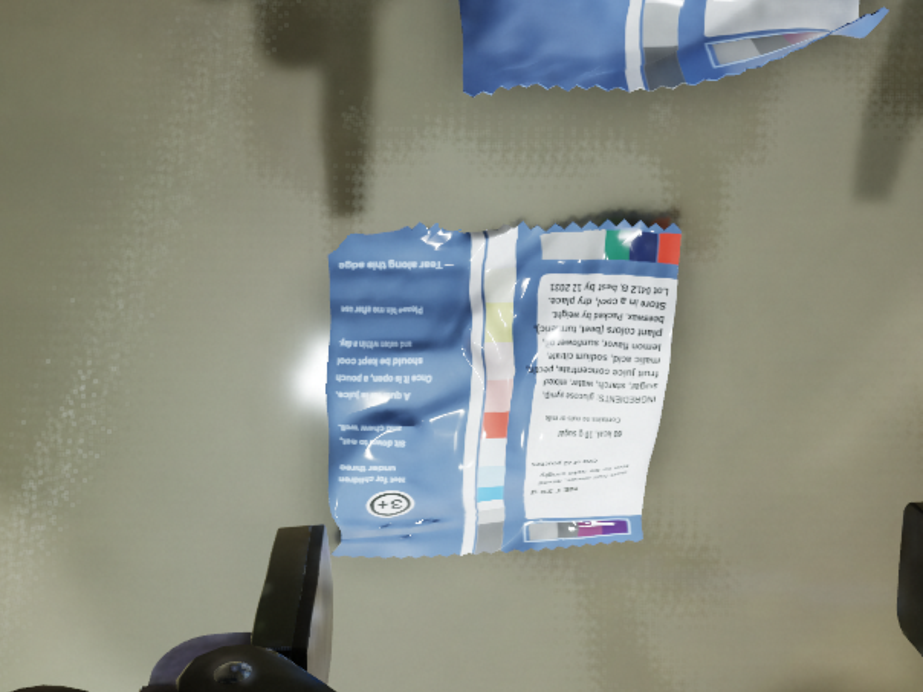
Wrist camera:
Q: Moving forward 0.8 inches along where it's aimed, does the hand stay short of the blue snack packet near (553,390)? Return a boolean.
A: True
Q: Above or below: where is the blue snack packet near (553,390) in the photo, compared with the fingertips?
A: Above.
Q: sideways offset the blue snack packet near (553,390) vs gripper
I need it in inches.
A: 0.1 inches left.
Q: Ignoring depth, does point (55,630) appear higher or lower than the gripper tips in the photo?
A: Lower.
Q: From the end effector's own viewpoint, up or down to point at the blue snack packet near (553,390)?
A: Up.
